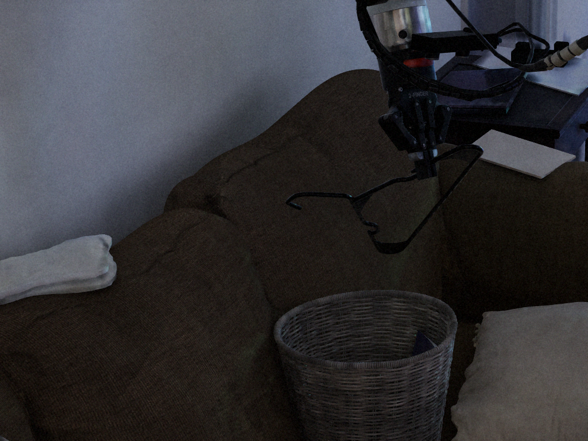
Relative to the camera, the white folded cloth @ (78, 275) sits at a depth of 1.94 m.
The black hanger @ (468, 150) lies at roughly 1.86 m from the camera.
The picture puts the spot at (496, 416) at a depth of 2.19 m.
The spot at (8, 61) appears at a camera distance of 2.05 m.
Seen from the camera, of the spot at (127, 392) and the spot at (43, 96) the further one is the spot at (43, 96).
